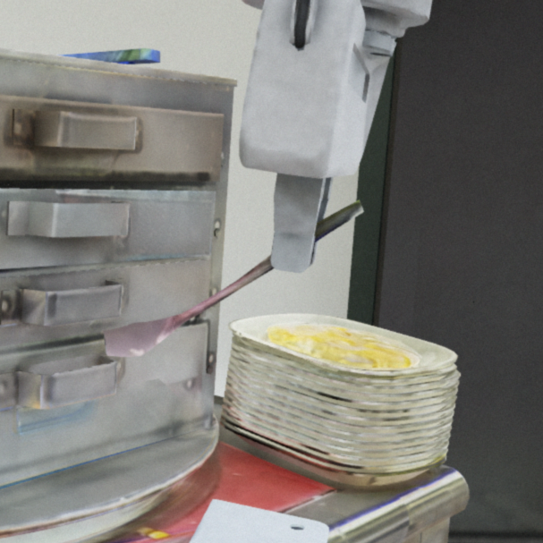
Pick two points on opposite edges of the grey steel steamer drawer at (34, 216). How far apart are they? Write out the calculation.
Actual size ≈ 5.1 cm
Opposite edges: (34, 188), (34, 266)
Apparent size = 266 - 188 = 78 px
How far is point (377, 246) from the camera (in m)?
2.198
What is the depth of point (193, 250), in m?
0.776
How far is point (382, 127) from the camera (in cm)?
217.3
